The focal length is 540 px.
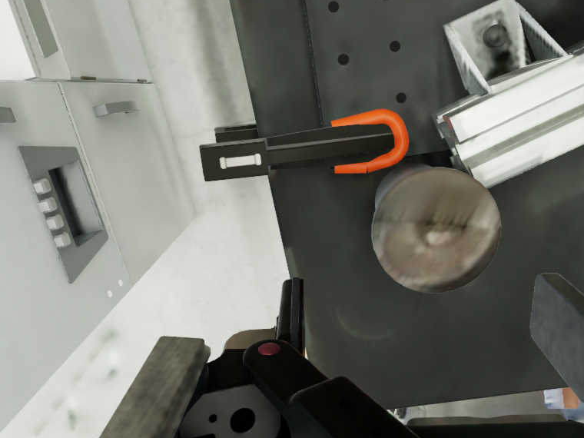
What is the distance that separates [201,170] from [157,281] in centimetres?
24.2

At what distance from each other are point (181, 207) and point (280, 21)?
2.291 ft

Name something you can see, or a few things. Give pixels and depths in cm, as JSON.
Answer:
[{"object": "toy cabinet door", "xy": [111, 138], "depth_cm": 72.4}, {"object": "black orange clamp", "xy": [378, 128], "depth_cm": 28.1}]

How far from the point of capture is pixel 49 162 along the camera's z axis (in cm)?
55.0

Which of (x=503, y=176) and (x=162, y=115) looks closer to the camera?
(x=503, y=176)

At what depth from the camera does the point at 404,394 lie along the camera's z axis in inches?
13.27

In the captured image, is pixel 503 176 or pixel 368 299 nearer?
pixel 503 176

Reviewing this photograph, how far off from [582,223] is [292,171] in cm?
17.2

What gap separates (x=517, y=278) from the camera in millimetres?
317

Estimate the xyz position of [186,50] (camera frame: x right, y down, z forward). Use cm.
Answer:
(-18.6, -29.9, 98.1)

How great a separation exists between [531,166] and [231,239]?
0.84 metres

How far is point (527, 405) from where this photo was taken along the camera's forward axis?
3.669ft

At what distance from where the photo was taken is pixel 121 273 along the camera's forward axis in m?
0.65

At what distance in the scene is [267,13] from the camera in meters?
0.29

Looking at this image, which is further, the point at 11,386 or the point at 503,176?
the point at 11,386

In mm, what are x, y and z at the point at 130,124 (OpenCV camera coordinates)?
(-234, -138, 808)

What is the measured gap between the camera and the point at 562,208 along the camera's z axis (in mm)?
307

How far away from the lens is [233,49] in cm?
97.8
